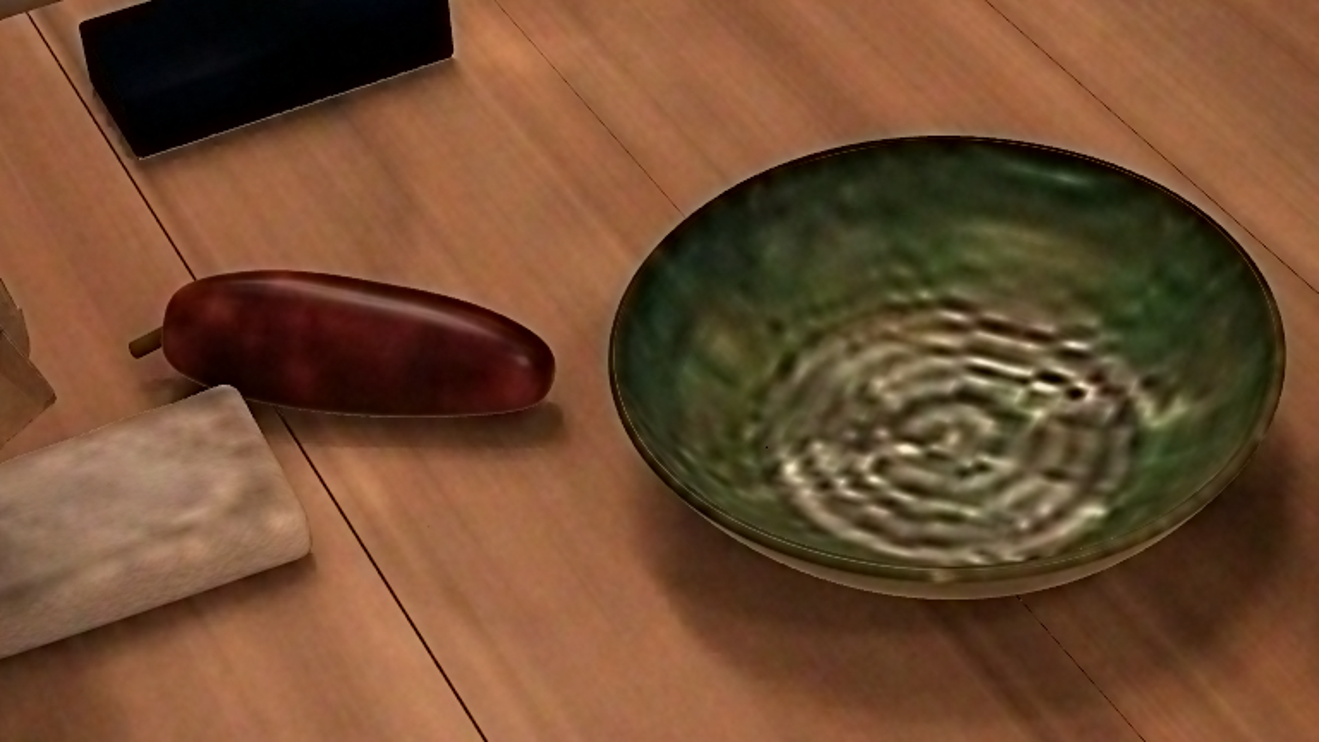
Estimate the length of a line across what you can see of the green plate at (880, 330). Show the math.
Physical size ≈ 20.1 cm
Opposite edges: (607, 367), (1286, 367)
Size in the image = 1286 - 607 = 679 px
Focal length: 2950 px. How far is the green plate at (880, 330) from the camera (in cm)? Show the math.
Distance = focal length × physical size / size in the image = 2950 × 20.1 / 679 = 87.3 cm
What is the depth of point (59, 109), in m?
1.094
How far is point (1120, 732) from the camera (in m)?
0.820
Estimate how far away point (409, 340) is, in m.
0.923
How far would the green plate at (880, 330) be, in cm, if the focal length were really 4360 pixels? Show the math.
Distance = focal length × physical size / size in the image = 4360 × 20.1 / 679 = 129.1 cm
